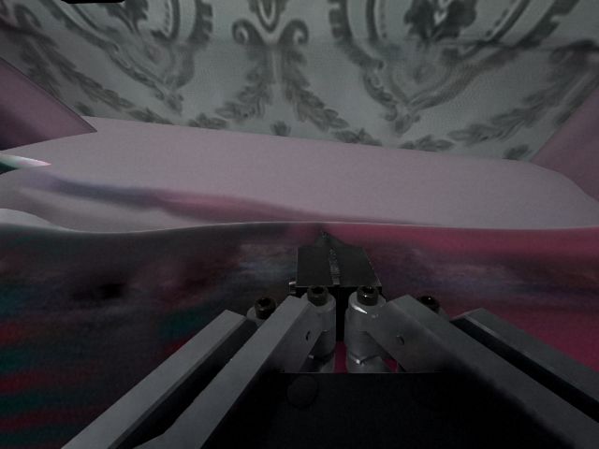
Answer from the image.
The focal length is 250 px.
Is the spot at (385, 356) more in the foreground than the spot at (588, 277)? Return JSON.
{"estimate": true}
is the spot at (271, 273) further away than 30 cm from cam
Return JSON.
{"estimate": false}
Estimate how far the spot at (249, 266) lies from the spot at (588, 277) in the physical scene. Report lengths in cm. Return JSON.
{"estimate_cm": 16.8}
